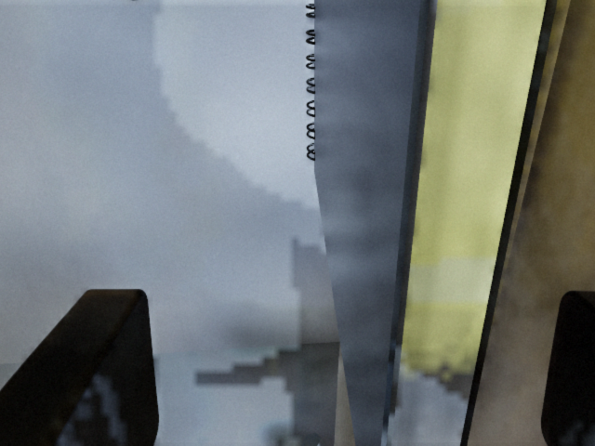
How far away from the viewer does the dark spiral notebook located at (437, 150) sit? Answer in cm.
4.7 cm

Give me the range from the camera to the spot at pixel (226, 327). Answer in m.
1.673 m

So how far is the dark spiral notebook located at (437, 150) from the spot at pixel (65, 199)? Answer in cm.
150.7 cm

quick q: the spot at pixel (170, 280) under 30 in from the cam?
no

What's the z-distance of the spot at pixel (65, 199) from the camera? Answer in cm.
141.3 cm

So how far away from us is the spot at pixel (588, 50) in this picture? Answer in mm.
67 mm

